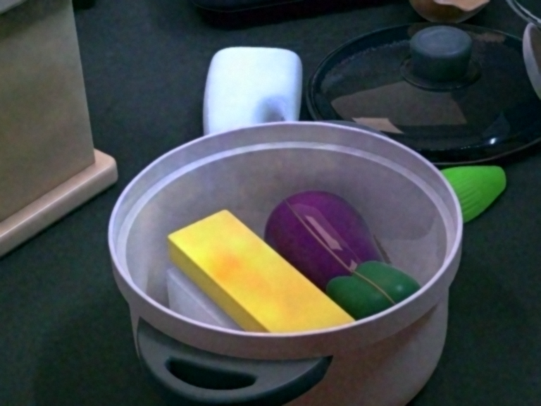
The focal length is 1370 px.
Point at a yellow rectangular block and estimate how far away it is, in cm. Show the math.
Location: (225, 251)
Edge pixels: (229, 316), (280, 256)
Size in the image = sqrt((280 - 229)^2 + (316 - 256)^2) = 79 px
True size: about 2.8 cm
Depth = focal length * true size / size in the image = 1370 * 2.8 / 79 = 48.6 cm
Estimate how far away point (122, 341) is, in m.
0.491
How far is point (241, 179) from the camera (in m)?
0.503
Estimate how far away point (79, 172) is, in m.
0.558
